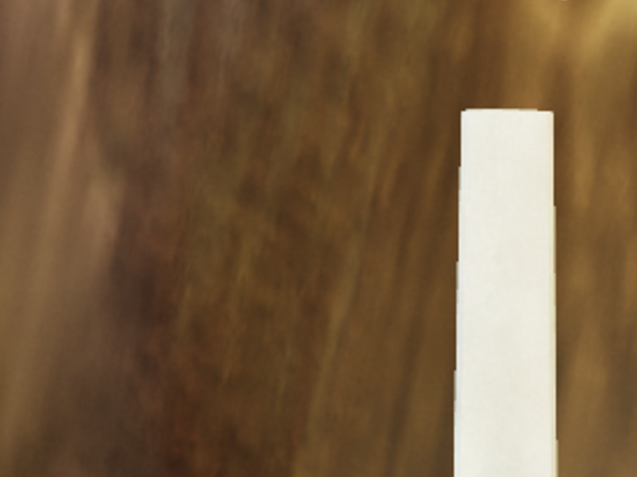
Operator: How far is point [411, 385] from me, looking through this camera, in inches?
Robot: 8.6 inches
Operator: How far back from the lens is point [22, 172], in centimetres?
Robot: 22.7 centimetres
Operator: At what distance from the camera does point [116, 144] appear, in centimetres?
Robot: 22.5 centimetres
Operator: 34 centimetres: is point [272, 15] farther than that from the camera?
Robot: no
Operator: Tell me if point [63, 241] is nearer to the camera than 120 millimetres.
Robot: no
